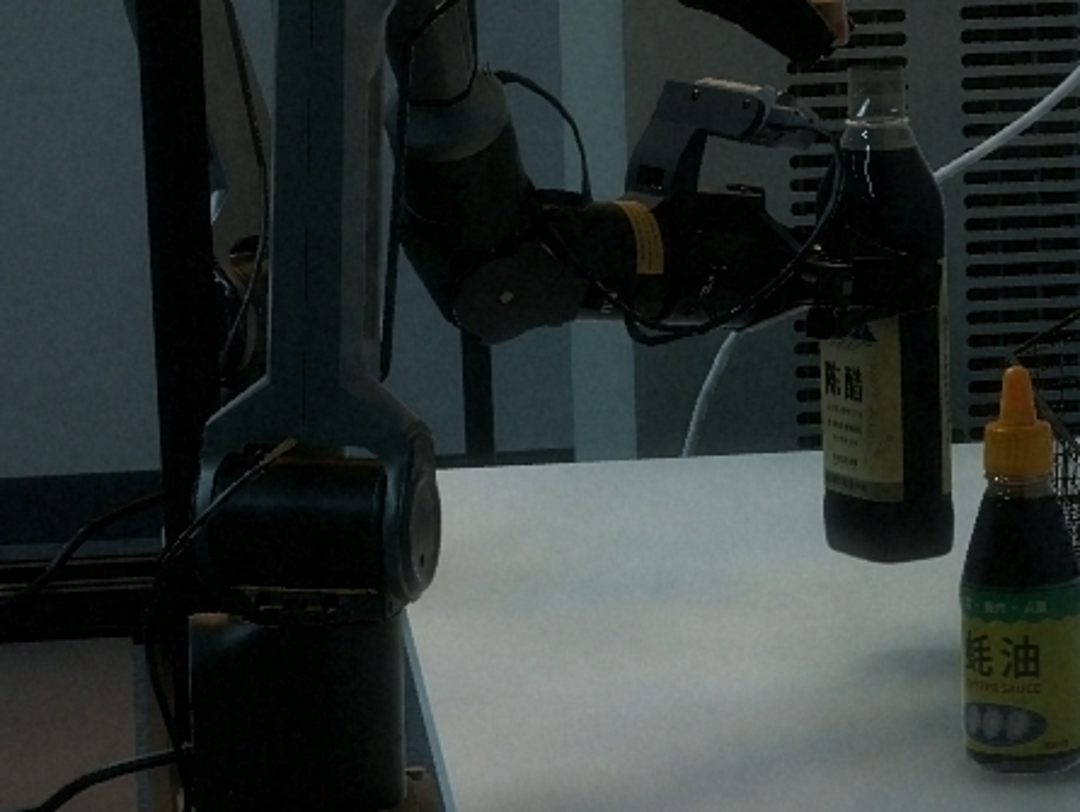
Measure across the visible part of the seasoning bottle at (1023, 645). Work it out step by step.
Actual span ~ 13.4 cm
Opposite edges: (1018, 475), (1027, 775)
Apparent span = sqrt((1027 - 1018)**2 + (775 - 475)**2) = 300 px
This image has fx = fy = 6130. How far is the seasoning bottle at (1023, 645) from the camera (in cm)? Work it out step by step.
Depth = focal length * actual span / apparent span = 6130 * 13.4 / 300 = 273.8 cm
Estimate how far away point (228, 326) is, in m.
3.146
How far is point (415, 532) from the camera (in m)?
2.593
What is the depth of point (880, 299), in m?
2.928
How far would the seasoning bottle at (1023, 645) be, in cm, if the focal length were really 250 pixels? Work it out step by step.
Depth = focal length * actual span / apparent span = 250 * 13.4 / 300 = 11.2 cm
